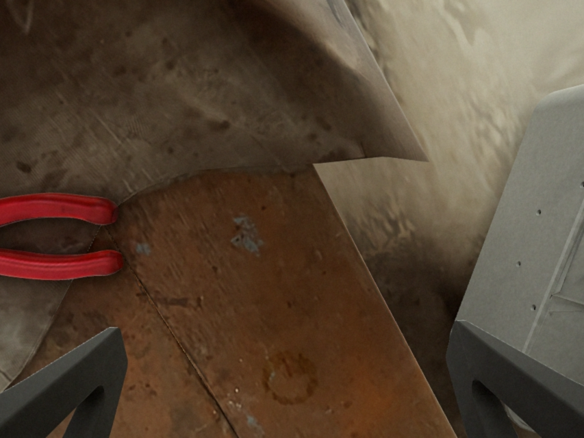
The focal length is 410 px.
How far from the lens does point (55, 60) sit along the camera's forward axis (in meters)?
0.27

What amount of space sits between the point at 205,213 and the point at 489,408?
22.7 cm

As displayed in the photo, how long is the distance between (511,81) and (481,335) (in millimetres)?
779

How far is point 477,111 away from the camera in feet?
2.45

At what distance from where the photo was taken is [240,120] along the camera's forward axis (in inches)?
11.01

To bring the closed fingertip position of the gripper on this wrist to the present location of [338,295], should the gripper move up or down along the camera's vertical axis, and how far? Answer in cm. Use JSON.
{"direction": "down", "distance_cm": 2.3}

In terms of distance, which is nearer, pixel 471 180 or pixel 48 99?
pixel 48 99

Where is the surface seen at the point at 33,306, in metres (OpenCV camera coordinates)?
(-0.195, 0.066, 0.295)

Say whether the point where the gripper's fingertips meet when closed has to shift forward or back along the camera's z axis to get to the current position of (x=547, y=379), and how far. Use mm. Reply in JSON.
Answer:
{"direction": "back", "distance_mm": 35}

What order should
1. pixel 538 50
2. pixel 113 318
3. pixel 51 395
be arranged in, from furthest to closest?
pixel 538 50, pixel 113 318, pixel 51 395

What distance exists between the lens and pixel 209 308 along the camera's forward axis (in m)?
0.30

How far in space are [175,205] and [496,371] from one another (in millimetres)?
241

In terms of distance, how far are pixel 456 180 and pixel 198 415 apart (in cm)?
62.9

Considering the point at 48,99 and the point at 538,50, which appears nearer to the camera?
the point at 48,99

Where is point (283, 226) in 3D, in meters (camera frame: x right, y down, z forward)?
(-0.007, 0.005, 0.292)

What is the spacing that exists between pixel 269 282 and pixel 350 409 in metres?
0.12

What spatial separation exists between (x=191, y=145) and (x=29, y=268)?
14.1 centimetres

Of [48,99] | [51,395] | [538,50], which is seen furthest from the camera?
[538,50]

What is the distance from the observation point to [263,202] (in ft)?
0.95

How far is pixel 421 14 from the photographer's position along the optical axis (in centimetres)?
72.1

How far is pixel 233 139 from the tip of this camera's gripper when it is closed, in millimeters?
196

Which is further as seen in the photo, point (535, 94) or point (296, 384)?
point (535, 94)

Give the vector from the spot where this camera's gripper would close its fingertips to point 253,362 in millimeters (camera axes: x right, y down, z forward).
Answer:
(-27, 75, 196)

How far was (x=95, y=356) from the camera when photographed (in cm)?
9.3

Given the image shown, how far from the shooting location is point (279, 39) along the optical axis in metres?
0.28

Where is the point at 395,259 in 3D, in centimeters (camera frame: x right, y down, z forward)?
(19.6, 7.8, 78.2)

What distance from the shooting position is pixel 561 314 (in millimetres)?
550
